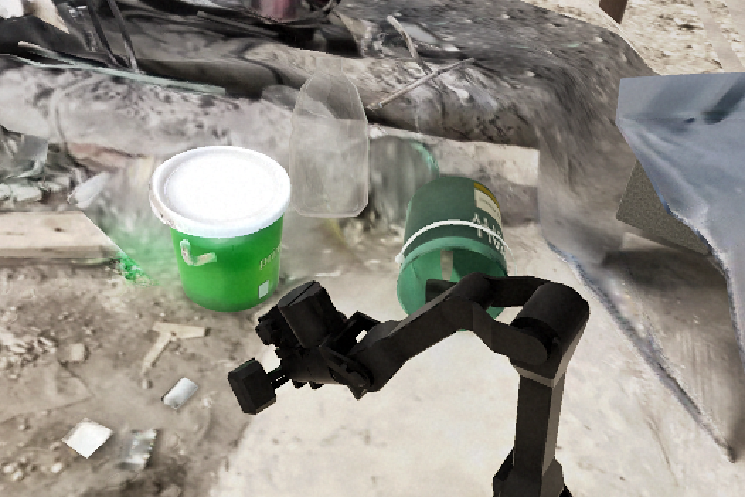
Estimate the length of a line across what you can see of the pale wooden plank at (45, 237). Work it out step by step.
Physical size ≈ 7.8 cm
Edge pixels: (45, 212), (45, 257)
Size in the image = 257 − 212 = 45 px
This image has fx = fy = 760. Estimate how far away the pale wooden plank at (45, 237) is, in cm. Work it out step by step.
Depth = focal length × physical size / size in the image = 760 × 7.8 / 45 = 131.7 cm
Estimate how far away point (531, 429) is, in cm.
78.5
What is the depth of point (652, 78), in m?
1.362
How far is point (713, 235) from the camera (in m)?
1.057
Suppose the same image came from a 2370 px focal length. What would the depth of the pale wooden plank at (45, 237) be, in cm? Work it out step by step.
Depth = focal length × physical size / size in the image = 2370 × 7.8 / 45 = 410.8 cm
